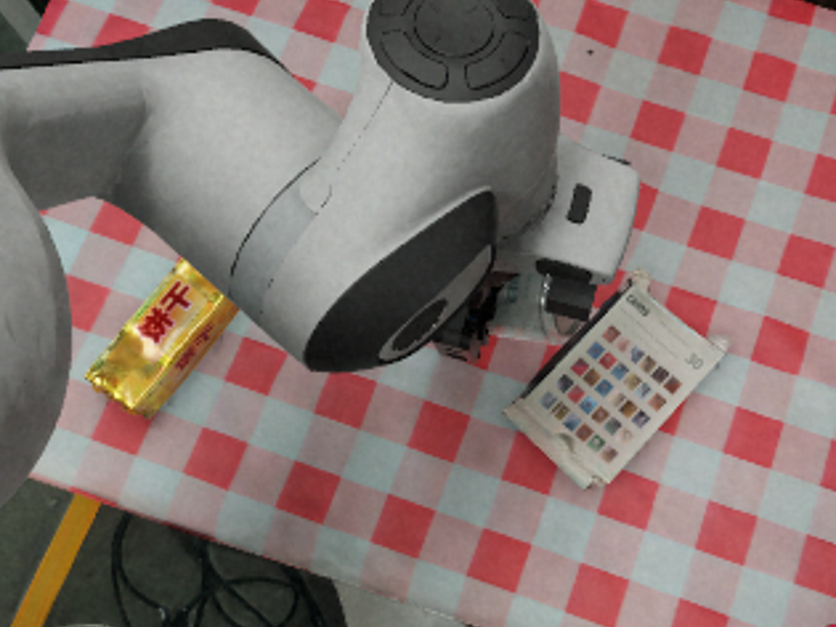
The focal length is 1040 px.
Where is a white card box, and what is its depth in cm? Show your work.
Location: (632, 397)
Edges: (547, 456), (674, 316)
Size in pixels = √((674 - 547)² + (456 - 316)²) = 189 px
Real size ≈ 15.8 cm
Depth = focal length × real size / size in pixels = 1040 × 15.8 / 189 = 86.9 cm
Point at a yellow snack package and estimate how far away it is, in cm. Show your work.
Location: (165, 362)
Edges: (131, 318), (193, 370)
Size in pixels = √((193 - 131)² + (370 - 318)²) = 81 px
Real size ≈ 6.5 cm
Depth = focal length × real size / size in pixels = 1040 × 6.5 / 81 = 83.5 cm
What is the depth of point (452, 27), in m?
0.408
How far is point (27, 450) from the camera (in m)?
0.261
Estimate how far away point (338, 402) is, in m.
0.843
